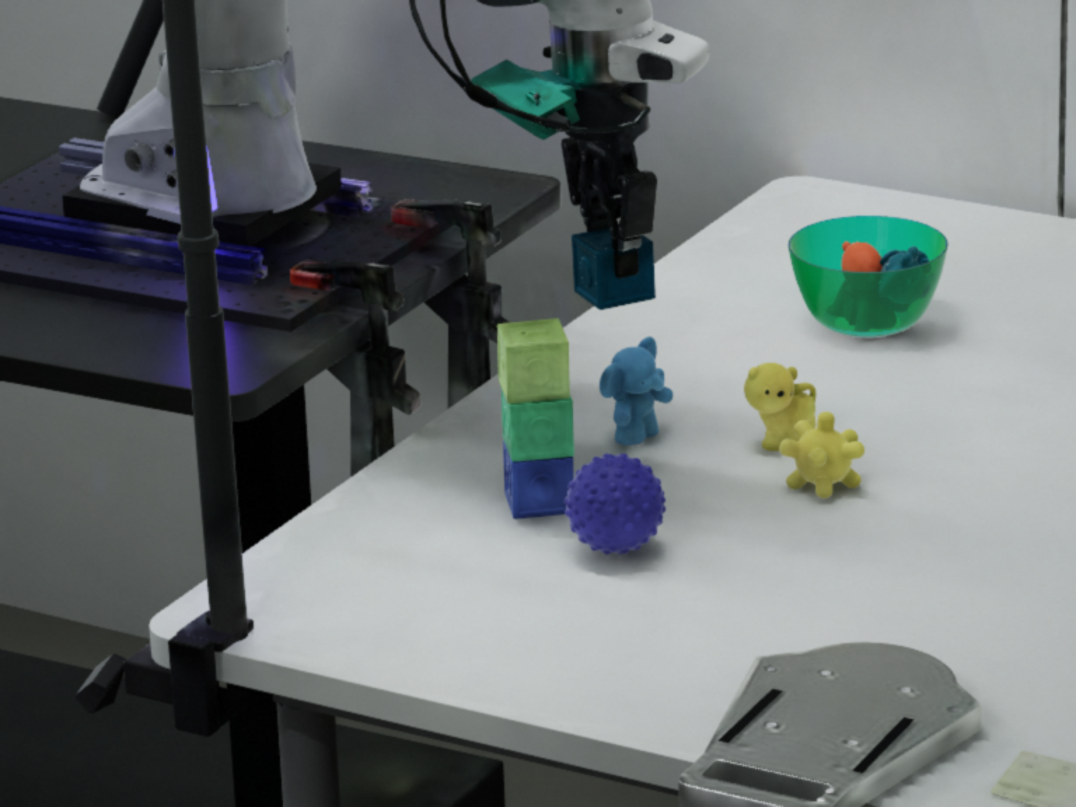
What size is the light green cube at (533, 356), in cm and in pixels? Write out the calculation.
Actual size ≈ 7.3 cm
Edges: (530, 320), (537, 400)
Size in pixels = √((537 - 530)² + (400 - 320)²) = 80 px
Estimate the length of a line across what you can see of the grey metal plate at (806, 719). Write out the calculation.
Actual size ≈ 20.0 cm
Edges: (720, 724), (980, 724)
Size in pixels = 980 - 720 = 260 px
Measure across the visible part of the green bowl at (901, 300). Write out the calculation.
Actual size ≈ 13.6 cm
Edges: (794, 276), (940, 276)
Size in pixels = 940 - 794 = 146 px
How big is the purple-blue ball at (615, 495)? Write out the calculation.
Actual size ≈ 8.2 cm
Edges: (615, 455), (615, 553)
Size in pixels = 553 - 455 = 98 px
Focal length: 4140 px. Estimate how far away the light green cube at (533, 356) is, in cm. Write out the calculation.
Depth = focal length · actual size / size in pixels = 4140 · 7.3 / 80 = 377.8 cm
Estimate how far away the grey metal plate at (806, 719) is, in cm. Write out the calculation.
Depth = focal length · actual size / size in pixels = 4140 · 20.0 / 260 = 318.5 cm
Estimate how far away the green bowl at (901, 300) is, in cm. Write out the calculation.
Depth = focal length · actual size / size in pixels = 4140 · 13.6 / 146 = 385.6 cm
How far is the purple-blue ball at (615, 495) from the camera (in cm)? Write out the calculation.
Depth = focal length · actual size / size in pixels = 4140 · 8.2 / 98 = 346.4 cm
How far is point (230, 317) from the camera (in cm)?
373.7
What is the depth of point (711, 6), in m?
4.329
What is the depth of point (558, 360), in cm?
352.5
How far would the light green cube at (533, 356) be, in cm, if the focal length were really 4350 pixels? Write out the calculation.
Depth = focal length · actual size / size in pixels = 4350 · 7.3 / 80 = 396.9 cm
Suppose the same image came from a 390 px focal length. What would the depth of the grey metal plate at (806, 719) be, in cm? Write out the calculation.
Depth = focal length · actual size / size in pixels = 390 · 20.0 / 260 = 30.0 cm
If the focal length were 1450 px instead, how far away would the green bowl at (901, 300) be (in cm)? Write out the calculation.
Depth = focal length · actual size / size in pixels = 1450 · 13.6 / 146 = 135.1 cm
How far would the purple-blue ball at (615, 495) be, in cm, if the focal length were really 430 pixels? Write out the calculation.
Depth = focal length · actual size / size in pixels = 430 · 8.2 / 98 = 36.0 cm
